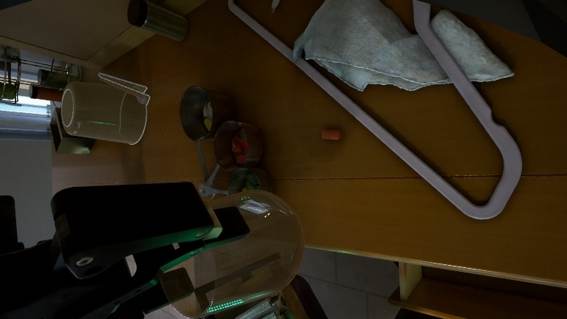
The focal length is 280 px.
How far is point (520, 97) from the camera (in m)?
0.228
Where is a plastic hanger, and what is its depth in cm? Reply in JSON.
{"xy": [515, 164], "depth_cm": 22.5}
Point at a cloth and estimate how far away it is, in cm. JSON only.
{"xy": [376, 59], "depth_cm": 27.1}
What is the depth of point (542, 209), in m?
0.220
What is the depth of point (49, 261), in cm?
10.8
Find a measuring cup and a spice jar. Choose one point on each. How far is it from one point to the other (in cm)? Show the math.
Measuring cup: pixel (253, 155), depth ≈ 38.4 cm
Spice jar: pixel (162, 25), depth ≈ 47.2 cm
Gap across the image ≈ 27.3 cm
Depth gap = 47.2 - 38.4 = 8.8 cm
Total distance = sqrt(gap across the image^2 + depth gap^2) = sqrt(27.3^2 + 8.8^2) = 28.7 cm
